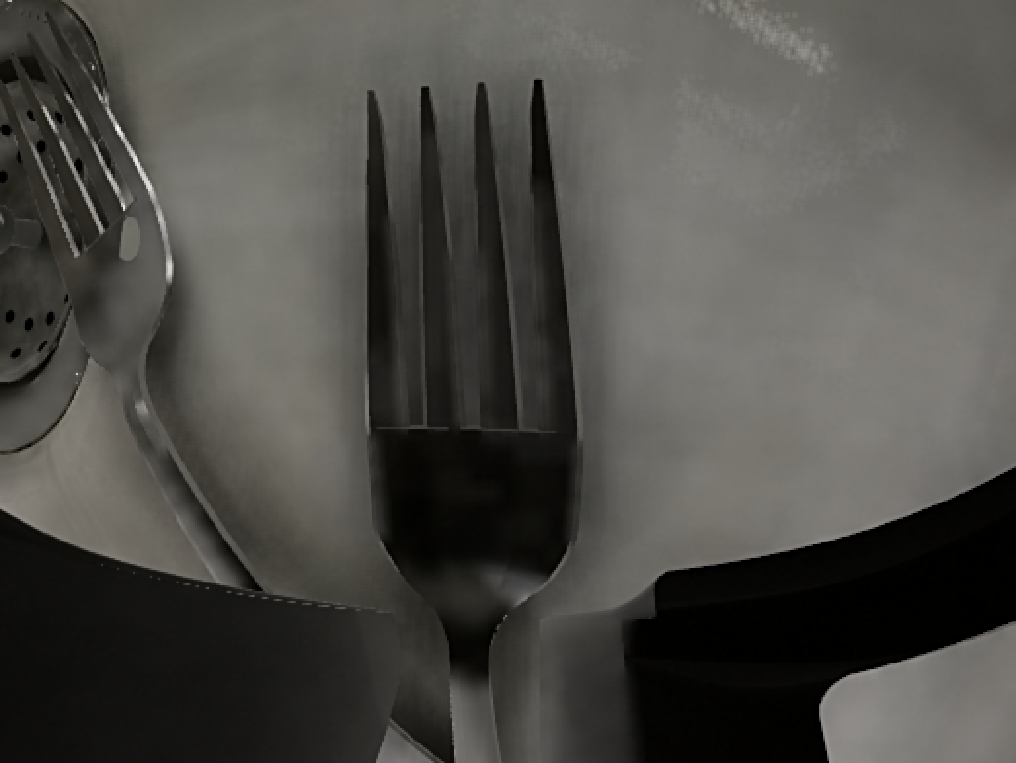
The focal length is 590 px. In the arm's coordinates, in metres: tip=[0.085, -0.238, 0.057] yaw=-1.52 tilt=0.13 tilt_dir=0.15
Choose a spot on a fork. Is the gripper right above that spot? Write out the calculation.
Fork: at (511, 481)
Where the gripper would land: (474, 608)
Error right in the picture ≈ 0.006 m
Error up in the picture ≈ 0.024 m
Picture right, in the arm's axes = (cos(yaw), sin(yaw)) = (cos(-1.52), sin(-1.52)) = (0.051, -0.999)
Picture up, in the arm's axes = (-sin(yaw), cos(yaw)) = (0.999, 0.051)
Move = error right · picture right + error up · picture up = 0.006 · (0.051, -0.999) + 0.024 · (0.999, 0.051) = (0.024, -0.005) m
Target = tip + move = (0.085, -0.238) + (0.024, -0.005) = (0.109, -0.243) m
Length of the move = √(0.024² + (-0.005)²) = 0.025 m
Lined up (within 0.02 m)? 0.025 ≥ 0.02, so no
